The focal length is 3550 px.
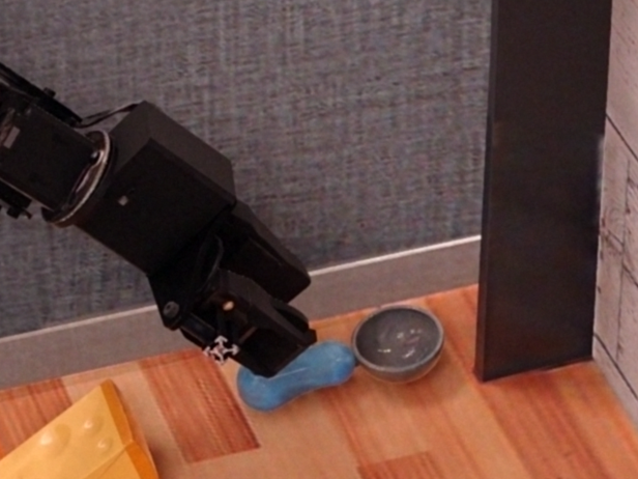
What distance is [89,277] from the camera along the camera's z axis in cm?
147.5

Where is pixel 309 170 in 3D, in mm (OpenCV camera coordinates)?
(-4, -29, 1481)

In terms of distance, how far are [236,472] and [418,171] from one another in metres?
0.192

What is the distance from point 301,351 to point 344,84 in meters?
0.163

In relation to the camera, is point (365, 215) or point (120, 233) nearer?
point (120, 233)

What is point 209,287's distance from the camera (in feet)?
4.278

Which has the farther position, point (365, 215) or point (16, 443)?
point (365, 215)

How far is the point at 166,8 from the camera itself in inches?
55.43

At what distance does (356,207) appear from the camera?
4.926ft

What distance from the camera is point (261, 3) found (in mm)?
1422

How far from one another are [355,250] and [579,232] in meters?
0.161

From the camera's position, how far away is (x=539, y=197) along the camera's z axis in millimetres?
1360

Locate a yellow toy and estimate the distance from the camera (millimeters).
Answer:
(91,459), 1339 millimeters

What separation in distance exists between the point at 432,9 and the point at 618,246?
148 mm

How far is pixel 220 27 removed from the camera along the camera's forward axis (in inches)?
55.99

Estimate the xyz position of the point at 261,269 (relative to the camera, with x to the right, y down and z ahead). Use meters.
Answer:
(-0.022, 0.011, 1.357)

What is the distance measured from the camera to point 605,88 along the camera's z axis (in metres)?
1.339

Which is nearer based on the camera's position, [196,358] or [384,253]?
[196,358]
